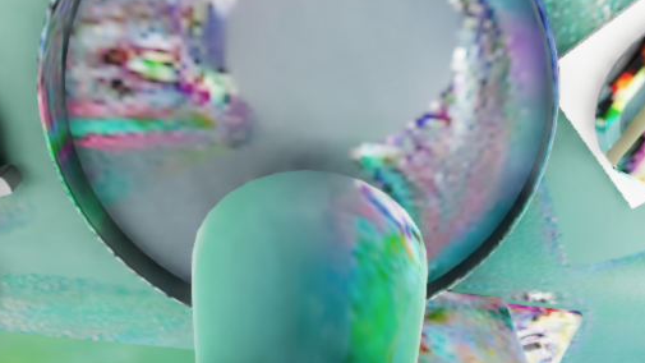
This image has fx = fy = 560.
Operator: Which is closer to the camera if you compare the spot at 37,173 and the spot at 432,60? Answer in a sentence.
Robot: Of the spot at 37,173 and the spot at 432,60, the shallower in depth is the spot at 432,60.
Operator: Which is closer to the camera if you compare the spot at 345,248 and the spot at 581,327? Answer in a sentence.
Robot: Of the spot at 345,248 and the spot at 581,327, the shallower in depth is the spot at 345,248.
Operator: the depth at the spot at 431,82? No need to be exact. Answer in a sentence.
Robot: In this image, the depth of the spot at 431,82 is roughly 6 inches.
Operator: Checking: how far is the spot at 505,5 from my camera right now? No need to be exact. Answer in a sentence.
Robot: The camera sees the spot at 505,5 at a depth of 6 inches.
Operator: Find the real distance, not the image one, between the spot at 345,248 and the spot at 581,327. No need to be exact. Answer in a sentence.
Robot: As the crow flies, the spot at 345,248 to the spot at 581,327 is 6 inches.
